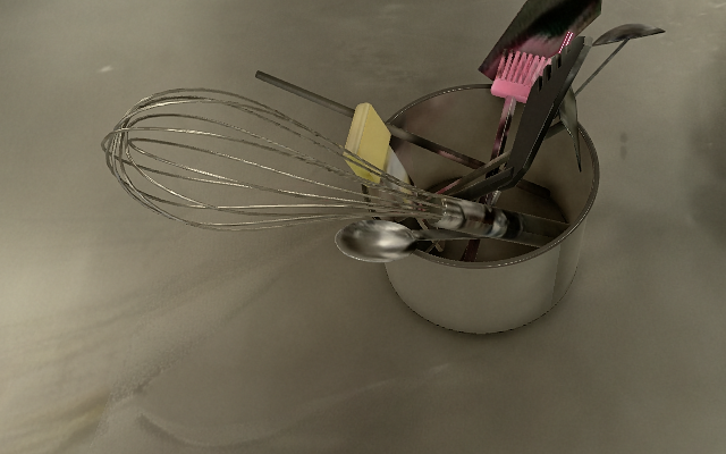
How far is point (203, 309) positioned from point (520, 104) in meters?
0.29

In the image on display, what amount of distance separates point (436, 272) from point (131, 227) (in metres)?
0.31

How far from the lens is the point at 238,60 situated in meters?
0.72

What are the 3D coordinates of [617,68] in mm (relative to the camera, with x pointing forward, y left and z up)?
(636, -231, 144)

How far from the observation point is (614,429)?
46.5 cm

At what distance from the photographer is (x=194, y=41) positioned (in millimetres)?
752

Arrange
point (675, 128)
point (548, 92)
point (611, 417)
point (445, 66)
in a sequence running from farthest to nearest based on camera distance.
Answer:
1. point (445, 66)
2. point (675, 128)
3. point (611, 417)
4. point (548, 92)

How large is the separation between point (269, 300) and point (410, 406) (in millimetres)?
144

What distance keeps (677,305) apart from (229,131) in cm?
41.8

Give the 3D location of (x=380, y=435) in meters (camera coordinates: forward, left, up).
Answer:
(0.488, -0.012, -0.145)

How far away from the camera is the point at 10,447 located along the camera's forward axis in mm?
527

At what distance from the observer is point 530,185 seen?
1.816ft

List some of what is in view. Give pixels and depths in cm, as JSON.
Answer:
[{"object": "steel spoon", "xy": [362, 241], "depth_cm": 43.7}, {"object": "steel ladle", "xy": [622, 30], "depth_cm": 44.3}, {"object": "thin dark rod", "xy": [469, 164], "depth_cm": 52.7}, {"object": "black slotted spatula", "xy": [525, 148], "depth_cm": 43.0}, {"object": "steel whisk", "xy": [494, 224], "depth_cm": 48.0}]

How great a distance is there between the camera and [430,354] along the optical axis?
1.687ft

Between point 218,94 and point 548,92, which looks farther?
point 218,94

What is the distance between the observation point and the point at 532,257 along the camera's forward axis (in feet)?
1.40

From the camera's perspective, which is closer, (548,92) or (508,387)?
(548,92)

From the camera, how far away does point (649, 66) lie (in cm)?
63.2
